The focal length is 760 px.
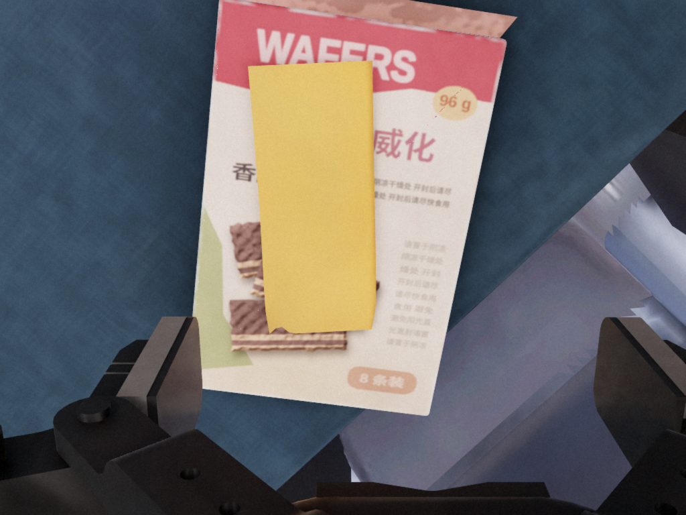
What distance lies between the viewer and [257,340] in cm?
30.3

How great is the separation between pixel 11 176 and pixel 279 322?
0.13 m

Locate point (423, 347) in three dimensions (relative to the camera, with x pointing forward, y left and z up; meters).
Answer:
(0.304, -0.032, -0.036)

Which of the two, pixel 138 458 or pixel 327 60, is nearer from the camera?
pixel 138 458

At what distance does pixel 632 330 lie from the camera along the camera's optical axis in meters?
0.15

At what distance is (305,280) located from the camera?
0.29 m

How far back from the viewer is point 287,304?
296 mm

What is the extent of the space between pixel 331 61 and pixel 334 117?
0.064 ft

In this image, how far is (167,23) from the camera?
293 mm

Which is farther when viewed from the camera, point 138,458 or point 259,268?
point 259,268

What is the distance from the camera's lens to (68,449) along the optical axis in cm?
11.0

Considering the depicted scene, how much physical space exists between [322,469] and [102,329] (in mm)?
357

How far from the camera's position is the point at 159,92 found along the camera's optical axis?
0.30 meters

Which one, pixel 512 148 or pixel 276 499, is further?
pixel 512 148

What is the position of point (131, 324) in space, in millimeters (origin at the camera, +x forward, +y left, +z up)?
(333, 93, -29)

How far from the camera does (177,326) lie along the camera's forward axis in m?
0.15

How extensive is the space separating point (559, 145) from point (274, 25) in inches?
4.95
